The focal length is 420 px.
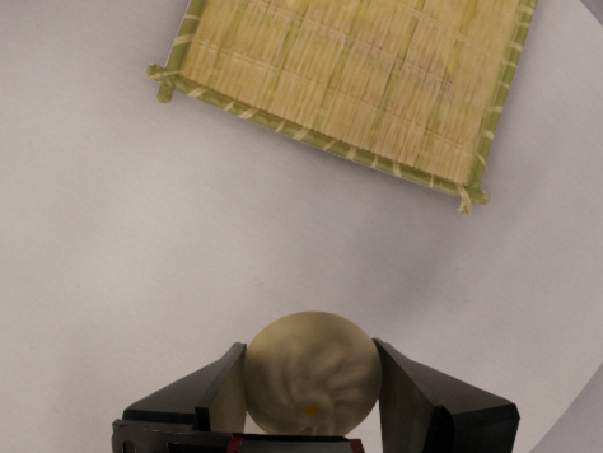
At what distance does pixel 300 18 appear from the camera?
0.749 ft

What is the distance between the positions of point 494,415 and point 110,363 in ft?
0.918

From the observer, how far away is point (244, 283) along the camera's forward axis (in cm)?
27.9

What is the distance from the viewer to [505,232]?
295 mm

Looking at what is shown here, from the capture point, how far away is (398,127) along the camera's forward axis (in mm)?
252

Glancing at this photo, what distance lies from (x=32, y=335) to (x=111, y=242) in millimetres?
111

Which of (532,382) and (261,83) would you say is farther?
(532,382)

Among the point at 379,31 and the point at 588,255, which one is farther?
the point at 588,255

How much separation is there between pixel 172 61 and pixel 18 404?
316mm

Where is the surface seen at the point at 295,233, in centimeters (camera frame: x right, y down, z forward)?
(-0.4, 0.5, 27.4)

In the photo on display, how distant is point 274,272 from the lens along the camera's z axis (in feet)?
0.918

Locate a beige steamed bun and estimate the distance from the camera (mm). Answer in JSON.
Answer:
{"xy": [337, 374], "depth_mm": 142}

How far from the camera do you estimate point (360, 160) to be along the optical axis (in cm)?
25.2

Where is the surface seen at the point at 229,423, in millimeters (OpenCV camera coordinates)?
(-22, 62, 119)

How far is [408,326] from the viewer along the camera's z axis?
30.5 centimetres

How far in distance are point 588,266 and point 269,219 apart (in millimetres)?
290

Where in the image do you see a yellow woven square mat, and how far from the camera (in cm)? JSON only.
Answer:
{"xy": [308, 8], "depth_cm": 22.7}

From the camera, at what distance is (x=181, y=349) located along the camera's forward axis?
28.7cm

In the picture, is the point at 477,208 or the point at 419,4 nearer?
the point at 419,4
